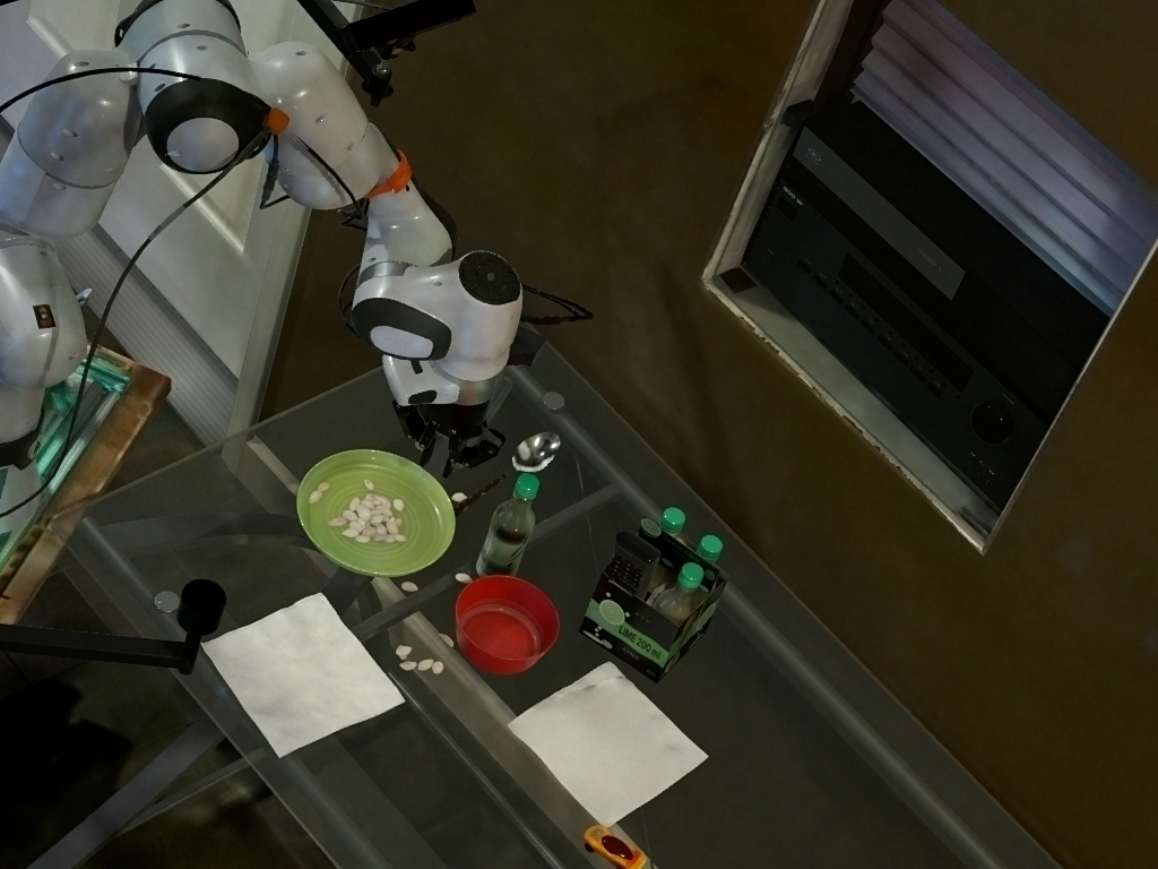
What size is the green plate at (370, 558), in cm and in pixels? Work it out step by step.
Real size ~ 18.7 cm
Endpoints: (298, 488), (452, 539)
Size in the image = sqrt((452 - 298)**2 + (539 - 488)**2) = 162 px
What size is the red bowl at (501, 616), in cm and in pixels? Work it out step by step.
Real size ~ 12.2 cm
Endpoints: (456, 624), (559, 624)
Size in the image = 559 - 456 = 103 px
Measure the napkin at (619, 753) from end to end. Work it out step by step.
Real size ~ 16.5 cm
Endpoints: (560, 690), (658, 794)
Size in the image = sqrt((658 - 560)**2 + (794 - 690)**2) = 143 px
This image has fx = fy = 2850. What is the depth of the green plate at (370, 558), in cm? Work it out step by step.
Depth = focal length * real size / size in the image = 2850 * 18.7 / 162 = 329.0 cm
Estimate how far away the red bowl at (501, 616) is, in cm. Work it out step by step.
Depth = focal length * real size / size in the image = 2850 * 12.2 / 103 = 337.6 cm
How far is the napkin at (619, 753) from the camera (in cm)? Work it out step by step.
Depth = focal length * real size / size in the image = 2850 * 16.5 / 143 = 328.8 cm
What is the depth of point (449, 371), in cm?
308.7
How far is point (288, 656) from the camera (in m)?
3.151
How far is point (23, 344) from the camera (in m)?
2.851
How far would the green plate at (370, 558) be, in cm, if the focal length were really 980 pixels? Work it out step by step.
Depth = focal length * real size / size in the image = 980 * 18.7 / 162 = 113.1 cm
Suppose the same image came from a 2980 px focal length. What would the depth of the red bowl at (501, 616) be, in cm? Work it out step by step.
Depth = focal length * real size / size in the image = 2980 * 12.2 / 103 = 353.0 cm
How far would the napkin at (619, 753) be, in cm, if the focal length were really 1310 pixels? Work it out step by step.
Depth = focal length * real size / size in the image = 1310 * 16.5 / 143 = 151.2 cm
